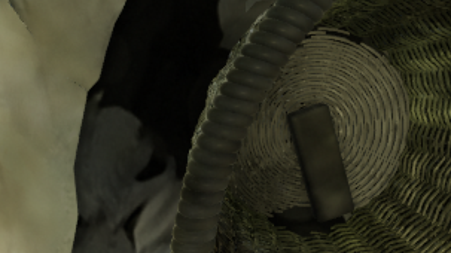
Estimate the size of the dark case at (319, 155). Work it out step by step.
True size: about 10.3 cm
Edges: (306, 107), (336, 217)
Size in the image = sqrt((336 - 306)^2 + (217 - 107)^2) = 114 px
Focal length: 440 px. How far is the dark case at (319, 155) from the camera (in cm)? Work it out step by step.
Depth = focal length * true size / size in the image = 440 * 10.3 / 114 = 39.8 cm
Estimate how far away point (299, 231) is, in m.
0.395
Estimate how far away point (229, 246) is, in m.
0.293
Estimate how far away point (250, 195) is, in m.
0.397
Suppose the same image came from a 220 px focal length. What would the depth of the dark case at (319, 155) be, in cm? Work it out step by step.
Depth = focal length * true size / size in the image = 220 * 10.3 / 114 = 19.9 cm
